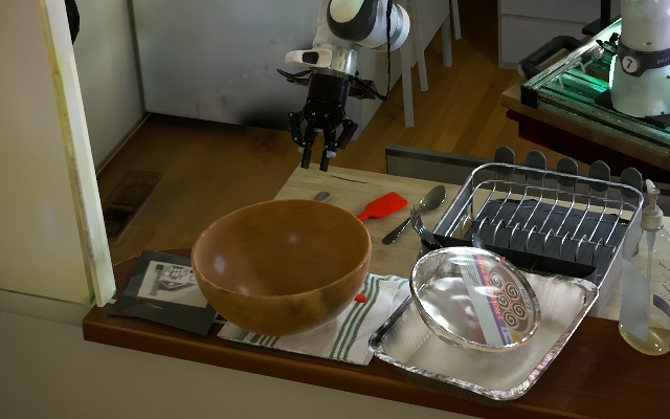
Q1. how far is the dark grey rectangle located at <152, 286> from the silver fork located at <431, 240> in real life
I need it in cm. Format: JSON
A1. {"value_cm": 48}

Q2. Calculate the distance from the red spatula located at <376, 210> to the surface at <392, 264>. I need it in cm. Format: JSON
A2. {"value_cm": 17}

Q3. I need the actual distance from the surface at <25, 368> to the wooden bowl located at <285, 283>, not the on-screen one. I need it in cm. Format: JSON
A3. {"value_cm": 49}

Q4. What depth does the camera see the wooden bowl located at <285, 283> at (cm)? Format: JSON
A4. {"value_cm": 273}

